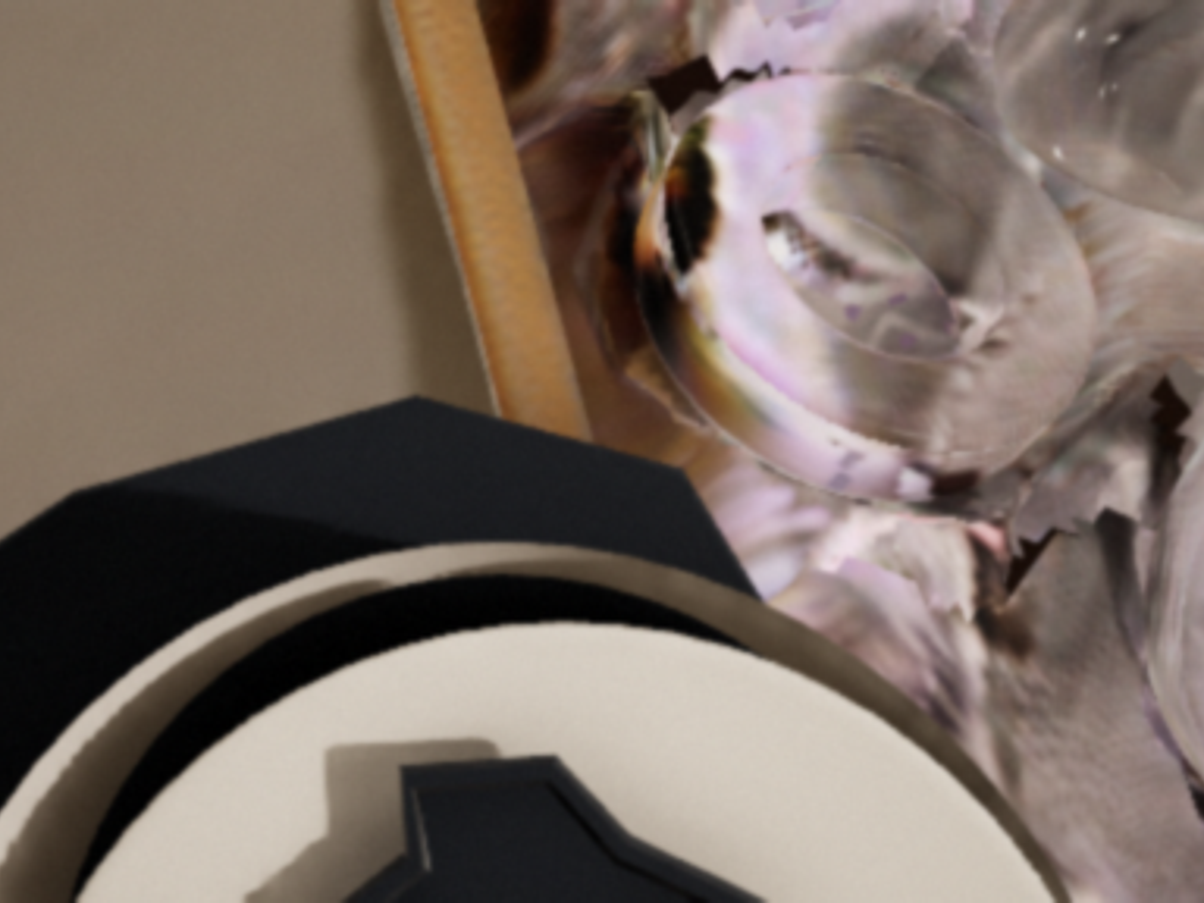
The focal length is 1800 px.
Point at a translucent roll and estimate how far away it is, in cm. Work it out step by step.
Pixel: (741, 145)
Edges: (694, 122), (1023, 451)
Span in pixels = √((1023 - 694)² + (451 - 122)²) = 465 px
Physical span ≈ 6.0 cm
Depth = focal length × physical span / span in pixels = 1800 × 6.0 / 465 = 23.2 cm
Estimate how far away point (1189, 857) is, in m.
0.21
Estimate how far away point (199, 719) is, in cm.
12.5
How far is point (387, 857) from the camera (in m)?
0.09
